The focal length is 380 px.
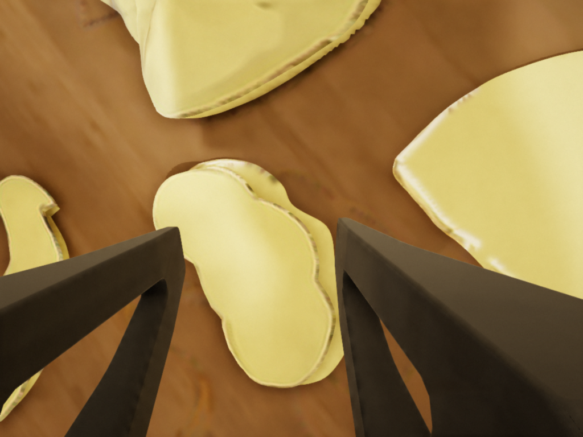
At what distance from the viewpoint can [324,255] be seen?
0.16m

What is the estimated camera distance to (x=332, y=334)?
0.16m

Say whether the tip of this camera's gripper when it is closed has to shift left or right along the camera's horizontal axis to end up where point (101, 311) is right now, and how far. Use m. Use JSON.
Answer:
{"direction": "left", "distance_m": 0.021}

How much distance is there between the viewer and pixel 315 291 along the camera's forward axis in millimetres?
159

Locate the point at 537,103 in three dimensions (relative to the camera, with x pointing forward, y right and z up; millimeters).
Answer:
(160, 103, 48)

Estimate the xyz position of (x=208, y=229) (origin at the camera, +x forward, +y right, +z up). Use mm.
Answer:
(165, -36, -5)

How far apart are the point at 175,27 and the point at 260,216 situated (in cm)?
8.0

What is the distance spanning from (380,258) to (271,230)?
10.9 centimetres

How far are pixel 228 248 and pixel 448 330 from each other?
136 millimetres

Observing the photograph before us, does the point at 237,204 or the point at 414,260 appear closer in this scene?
the point at 414,260

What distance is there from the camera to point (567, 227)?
0.15m

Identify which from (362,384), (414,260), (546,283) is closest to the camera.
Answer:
(414,260)

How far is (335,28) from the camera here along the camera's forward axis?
0.531 feet

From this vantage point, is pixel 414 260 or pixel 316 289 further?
pixel 316 289

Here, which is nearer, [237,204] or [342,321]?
[342,321]

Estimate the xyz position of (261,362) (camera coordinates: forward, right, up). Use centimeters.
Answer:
(15.8, -1.2, -6.0)

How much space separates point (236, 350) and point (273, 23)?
13.5 centimetres

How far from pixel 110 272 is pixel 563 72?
0.616 feet

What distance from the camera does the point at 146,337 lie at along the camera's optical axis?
8.1 centimetres

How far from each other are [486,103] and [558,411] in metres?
0.17

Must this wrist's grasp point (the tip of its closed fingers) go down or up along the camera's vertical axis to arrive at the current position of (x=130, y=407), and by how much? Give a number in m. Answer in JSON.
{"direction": "down", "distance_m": 0.029}

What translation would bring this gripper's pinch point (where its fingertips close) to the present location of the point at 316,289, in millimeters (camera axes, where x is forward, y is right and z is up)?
(60, 19, -23)

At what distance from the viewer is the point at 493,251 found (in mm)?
157

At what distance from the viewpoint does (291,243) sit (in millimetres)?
161

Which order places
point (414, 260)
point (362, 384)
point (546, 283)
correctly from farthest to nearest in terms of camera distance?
point (546, 283) → point (362, 384) → point (414, 260)

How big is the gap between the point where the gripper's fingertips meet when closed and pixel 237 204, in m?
0.07

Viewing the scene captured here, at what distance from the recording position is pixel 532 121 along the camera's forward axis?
16.0 centimetres
